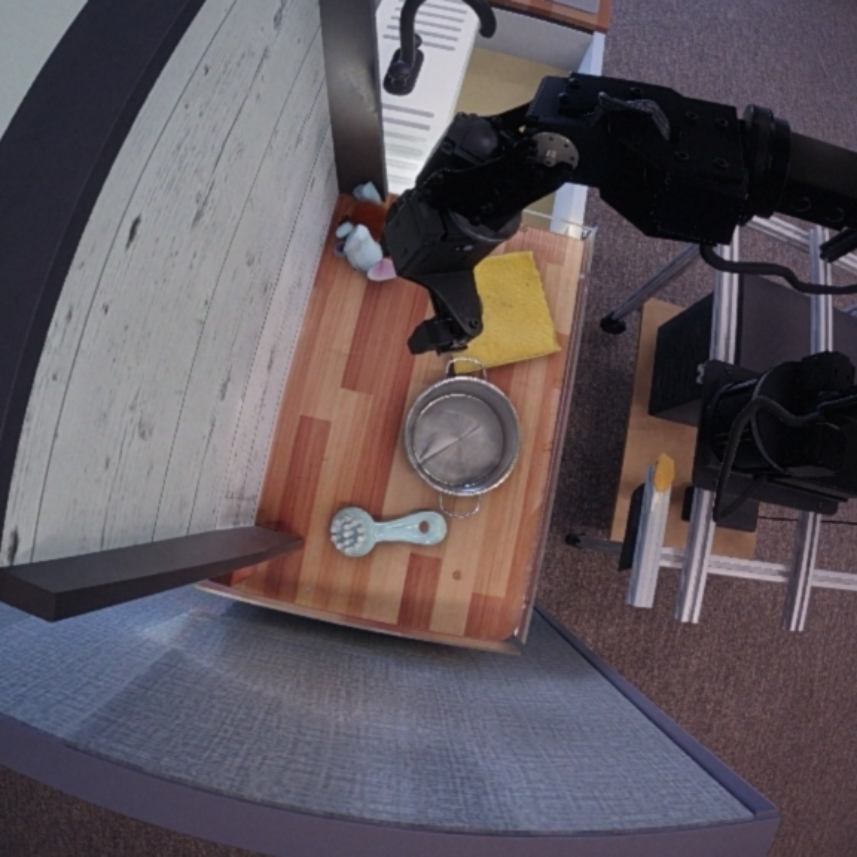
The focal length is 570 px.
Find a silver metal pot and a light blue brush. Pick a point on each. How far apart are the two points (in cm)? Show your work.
Silver metal pot: at (454, 418), depth ≈ 49.9 cm
Light blue brush: at (356, 539), depth ≈ 46.1 cm
Gap in the image plane ≈ 12.8 cm
Depth gap = 49.9 − 46.1 = 3.8 cm
Straight-line distance = √(gap in the image plane² + depth gap²) = √(12.8² + 3.8²) = 13.4 cm
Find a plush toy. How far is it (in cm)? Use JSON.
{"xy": [365, 240], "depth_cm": 47.7}
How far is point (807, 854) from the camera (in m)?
1.016
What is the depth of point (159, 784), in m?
0.208
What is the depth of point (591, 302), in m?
1.101
